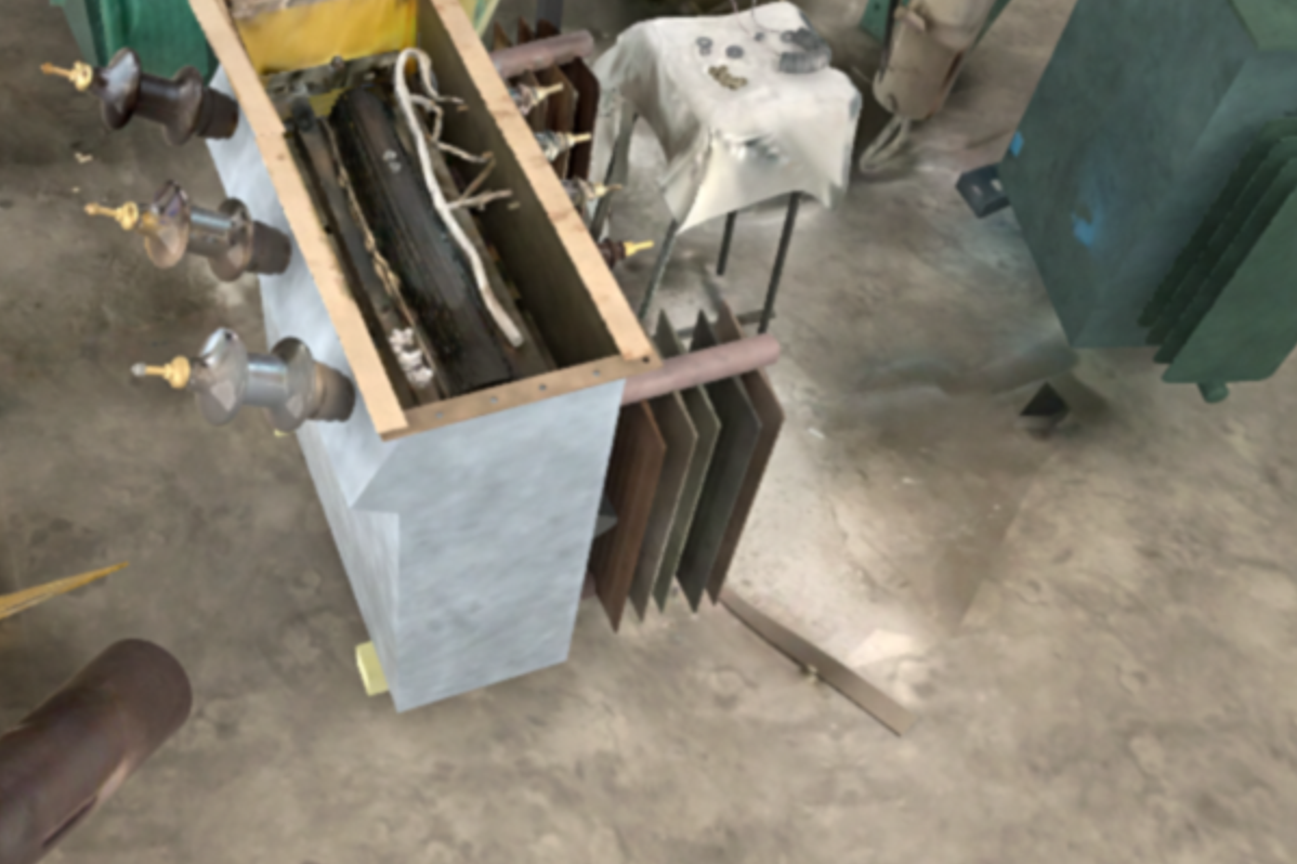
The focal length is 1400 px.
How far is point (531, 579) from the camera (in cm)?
234.9
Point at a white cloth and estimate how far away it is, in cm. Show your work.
Location: (728, 174)
Endpoints: (710, 17), (734, 209)
Size in pixels = √((734 - 710)² + (209 - 17)²) = 193 px
True size ≈ 37.6 cm
Distance = focal length · true size / size in pixels = 1400 · 37.6 / 193 = 272.7 cm
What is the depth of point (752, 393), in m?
2.174
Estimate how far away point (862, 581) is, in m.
2.877
